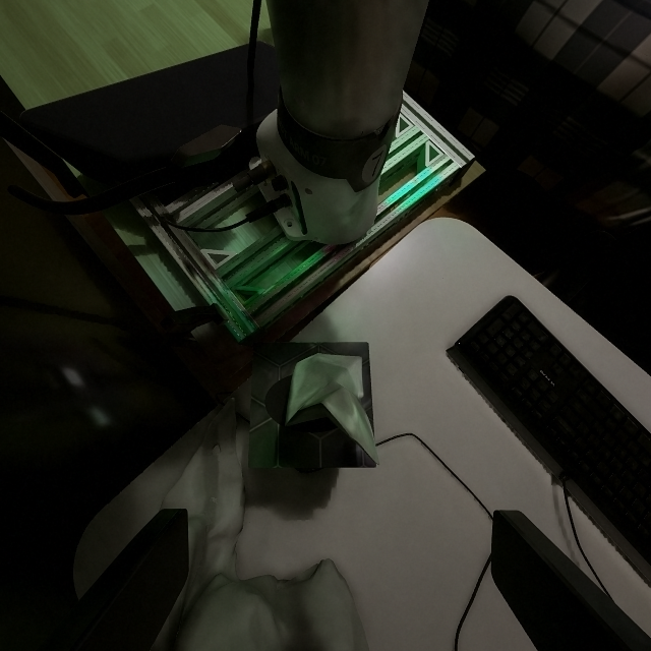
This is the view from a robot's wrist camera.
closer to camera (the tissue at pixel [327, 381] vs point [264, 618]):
the tissue at pixel [327, 381]
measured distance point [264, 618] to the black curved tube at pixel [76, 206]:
55 cm
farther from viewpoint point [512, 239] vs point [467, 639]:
point [512, 239]
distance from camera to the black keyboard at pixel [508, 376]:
30 cm
